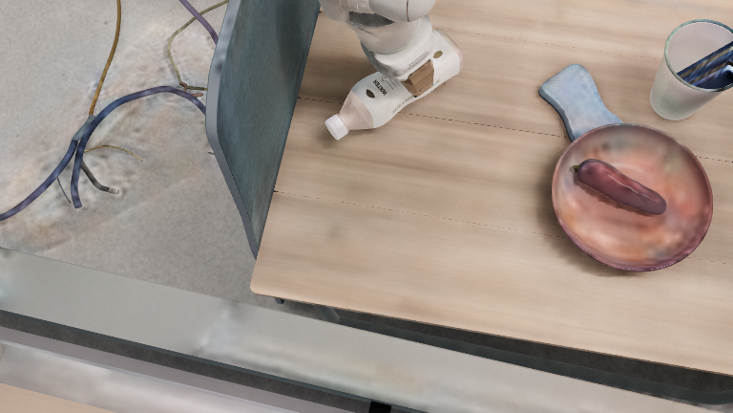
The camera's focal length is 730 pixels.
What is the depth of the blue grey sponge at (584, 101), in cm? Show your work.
True size ~ 6.3 cm
Opposite edges: (561, 117), (598, 92)
Size in the image = sqrt((598 - 561)**2 + (117 - 92)**2) = 45 px
Depth = focal length * true size / size in the image = 730 * 6.3 / 45 = 102.2 cm
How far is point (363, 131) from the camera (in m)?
1.057
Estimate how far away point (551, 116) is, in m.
1.049
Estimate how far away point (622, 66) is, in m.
1.068
